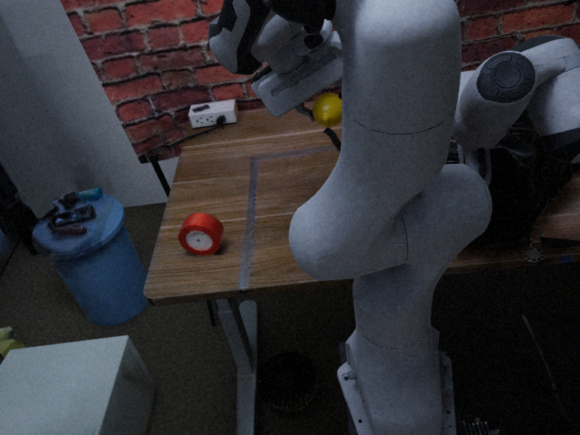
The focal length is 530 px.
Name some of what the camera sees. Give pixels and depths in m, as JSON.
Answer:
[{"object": "red tape roll", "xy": [202, 236], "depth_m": 1.122}, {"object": "yellow lemon", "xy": [332, 106], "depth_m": 0.968}, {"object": "white power outlet box", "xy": [220, 112], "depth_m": 1.550}, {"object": "blue tapered cylinder", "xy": [115, 281], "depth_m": 2.067}]

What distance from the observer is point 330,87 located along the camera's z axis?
1579mm

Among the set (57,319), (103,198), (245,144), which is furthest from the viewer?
(57,319)

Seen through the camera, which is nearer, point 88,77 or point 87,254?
point 87,254

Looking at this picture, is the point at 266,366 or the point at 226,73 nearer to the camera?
the point at 226,73

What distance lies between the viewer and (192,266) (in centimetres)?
114.2

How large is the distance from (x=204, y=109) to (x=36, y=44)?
111.8cm

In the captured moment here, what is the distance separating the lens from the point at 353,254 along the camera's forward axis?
60.0 cm

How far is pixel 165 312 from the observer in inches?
87.19

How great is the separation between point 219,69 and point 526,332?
140.2cm

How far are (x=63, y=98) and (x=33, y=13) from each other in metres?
0.381

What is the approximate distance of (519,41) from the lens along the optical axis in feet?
5.006

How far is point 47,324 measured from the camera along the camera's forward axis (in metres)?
2.257

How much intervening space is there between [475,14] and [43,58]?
1.771 metres

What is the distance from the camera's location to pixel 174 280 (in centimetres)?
111.7

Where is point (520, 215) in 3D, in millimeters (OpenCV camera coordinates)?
(436, -4, 995)

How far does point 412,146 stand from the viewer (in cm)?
48.8

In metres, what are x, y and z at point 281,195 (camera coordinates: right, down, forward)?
(-0.021, -0.054, 1.285)
